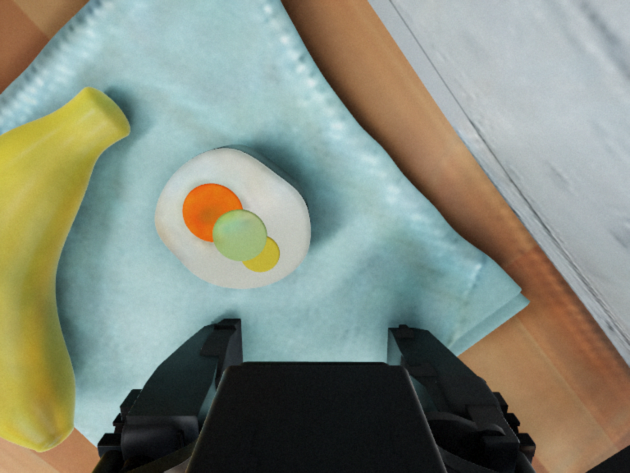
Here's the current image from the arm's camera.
[INFO] the spot at pixel (32, 333) z distance from camera (cm): 9.8
[INFO] the spot at pixel (376, 424) camera depth (cm): 4.3
[INFO] farther from viewpoint the spot at pixel (257, 199) vs the spot at pixel (98, 373): spot at pixel (98, 373)
[INFO] distance from the spot at pixel (98, 373) to the spot at pixel (376, 424) (cm): 11.5
[INFO] camera range to the spot at pixel (97, 354) (cm): 12.1
